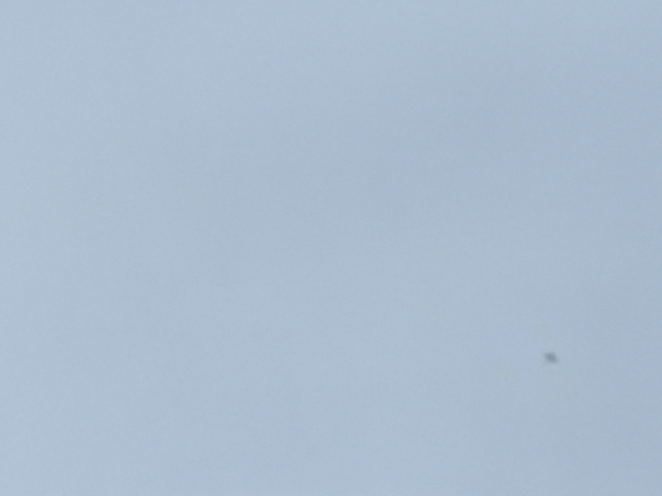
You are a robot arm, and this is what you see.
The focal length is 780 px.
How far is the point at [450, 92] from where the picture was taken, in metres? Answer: 0.228 metres
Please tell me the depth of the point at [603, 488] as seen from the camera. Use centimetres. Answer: 16.7 centimetres
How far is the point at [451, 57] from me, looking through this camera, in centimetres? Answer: 23.5 centimetres
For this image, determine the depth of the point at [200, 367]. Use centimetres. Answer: 20.3 centimetres
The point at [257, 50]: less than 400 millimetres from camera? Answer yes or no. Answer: yes
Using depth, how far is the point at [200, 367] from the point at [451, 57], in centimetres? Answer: 11.7 centimetres
